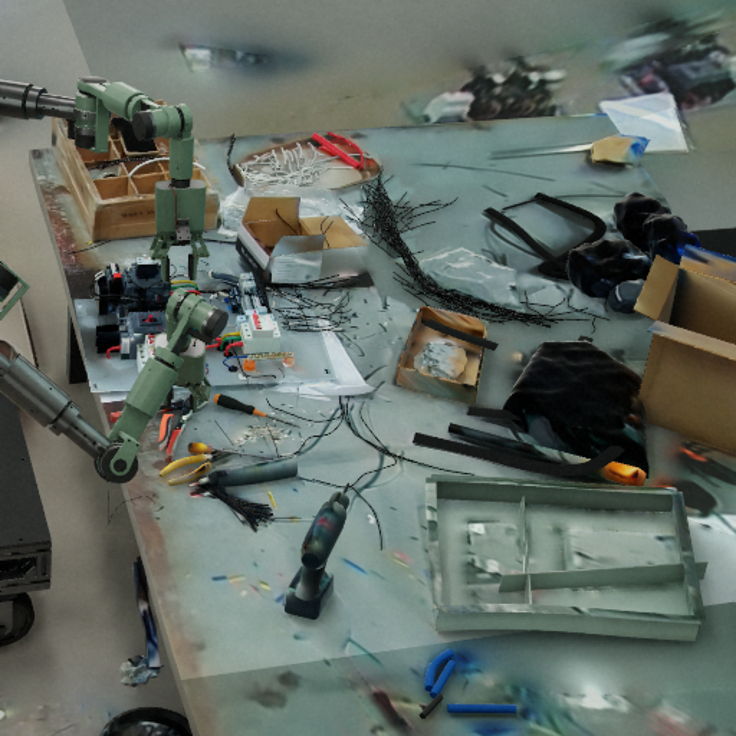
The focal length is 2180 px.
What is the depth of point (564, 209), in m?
5.113
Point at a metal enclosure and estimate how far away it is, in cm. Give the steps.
Position in the image: (554, 565)
Opposite edges: (428, 552), (707, 563)
Size in the image = sqrt((707 - 428)^2 + (563 - 552)^2) = 279 px
Real size ≈ 52.9 cm
Distance from the camera = focal length * real size / size in the image = 2180 * 52.9 / 279 = 413.3 cm
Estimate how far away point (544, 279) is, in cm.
487.2
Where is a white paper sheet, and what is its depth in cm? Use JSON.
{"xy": [341, 385], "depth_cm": 448.3}
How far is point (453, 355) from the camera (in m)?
4.561
